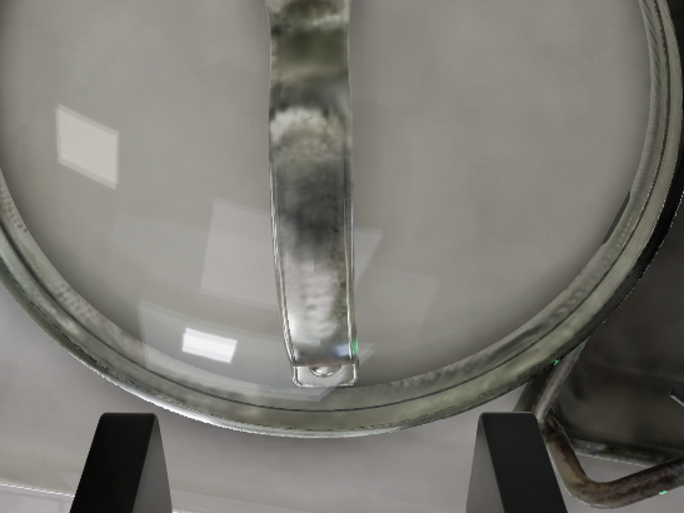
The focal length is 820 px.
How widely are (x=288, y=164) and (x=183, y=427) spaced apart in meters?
0.127

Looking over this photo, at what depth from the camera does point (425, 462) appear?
25.7 centimetres

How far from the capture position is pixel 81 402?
0.788ft

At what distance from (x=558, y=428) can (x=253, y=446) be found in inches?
3.59

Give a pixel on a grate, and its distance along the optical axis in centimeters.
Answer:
(628,487), 21.6 centimeters

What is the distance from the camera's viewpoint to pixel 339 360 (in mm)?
174

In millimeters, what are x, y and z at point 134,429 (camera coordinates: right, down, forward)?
(-26, 22, 103)

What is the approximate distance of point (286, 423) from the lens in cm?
23.3

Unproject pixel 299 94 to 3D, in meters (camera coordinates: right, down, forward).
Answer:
(-0.008, -0.029, 0.145)

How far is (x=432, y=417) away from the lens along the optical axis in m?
0.230

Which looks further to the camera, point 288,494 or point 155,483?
point 288,494

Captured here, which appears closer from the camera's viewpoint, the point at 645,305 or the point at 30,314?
the point at 30,314

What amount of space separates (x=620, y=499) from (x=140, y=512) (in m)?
0.157

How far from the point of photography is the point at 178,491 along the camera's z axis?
0.826ft

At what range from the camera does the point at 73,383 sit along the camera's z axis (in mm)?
238

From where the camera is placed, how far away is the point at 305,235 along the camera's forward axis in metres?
0.150

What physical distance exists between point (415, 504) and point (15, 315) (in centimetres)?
13.4

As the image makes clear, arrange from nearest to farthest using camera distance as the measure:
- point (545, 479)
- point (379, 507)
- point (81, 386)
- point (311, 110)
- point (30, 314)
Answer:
point (545, 479), point (311, 110), point (30, 314), point (81, 386), point (379, 507)
